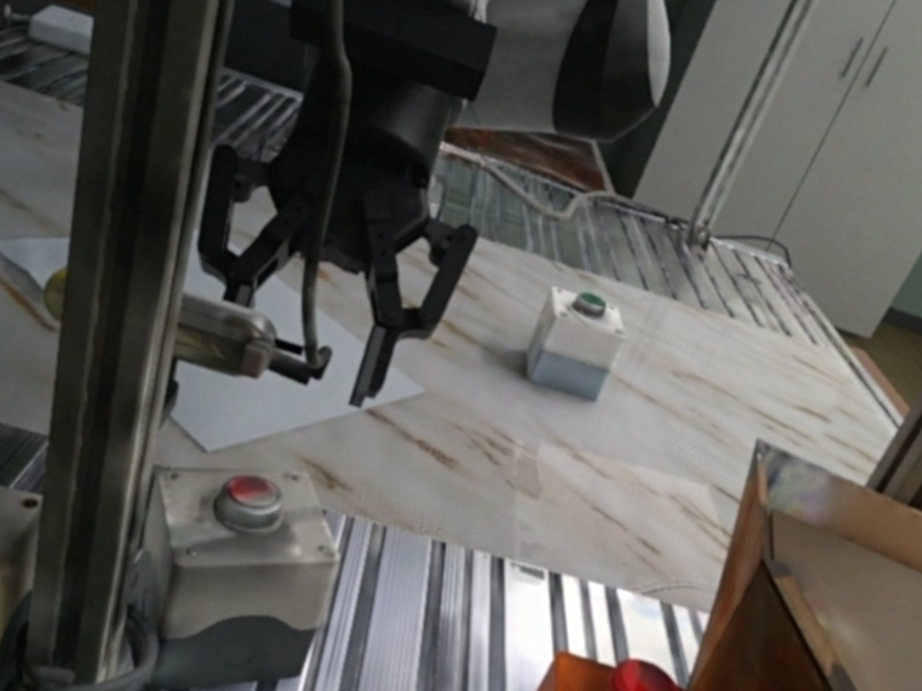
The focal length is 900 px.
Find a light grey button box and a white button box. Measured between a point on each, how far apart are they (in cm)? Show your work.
Light grey button box: at (263, 556), depth: about 40.4 cm
White button box: at (574, 353), depth: about 80.4 cm
Difference in the image plane: about 21.1 cm
Depth difference = 80.4 - 40.4 = 40.0 cm
Distance = sqrt(difference in the image plane^2 + depth difference^2) = sqrt(21.1^2 + 40.0^2) = 45.2 cm
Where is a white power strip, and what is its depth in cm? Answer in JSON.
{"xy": [54, 32], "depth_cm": 119.0}
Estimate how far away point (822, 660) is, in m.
0.355
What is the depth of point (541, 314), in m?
0.848
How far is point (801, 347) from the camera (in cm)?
116.4
